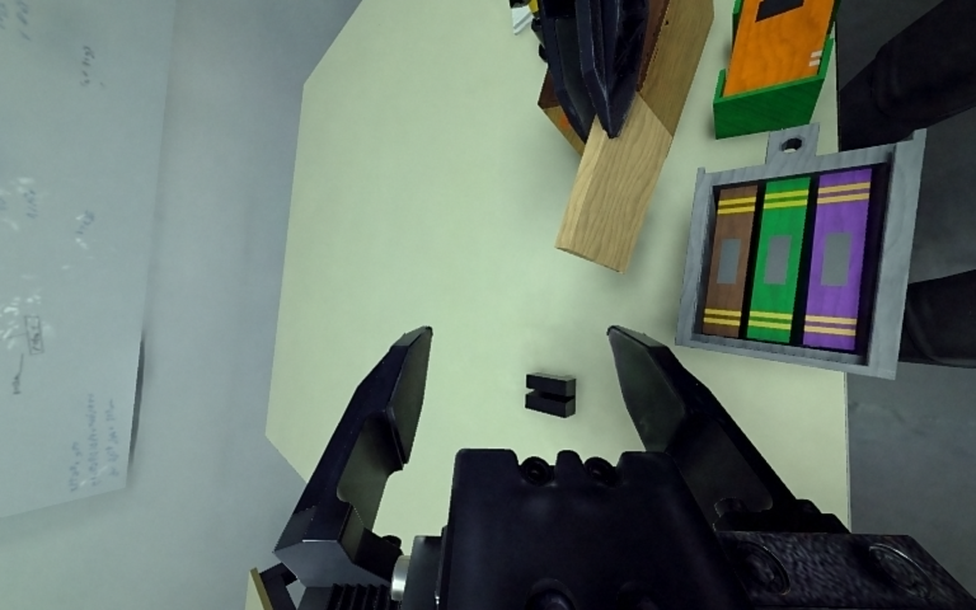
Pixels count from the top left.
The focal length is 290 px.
The straight-line distance between the small box at (x=802, y=93) and the light brown slab at (x=604, y=228) is 15 cm.
The longest measurement of the green book at (x=773, y=292) is around 8 cm.
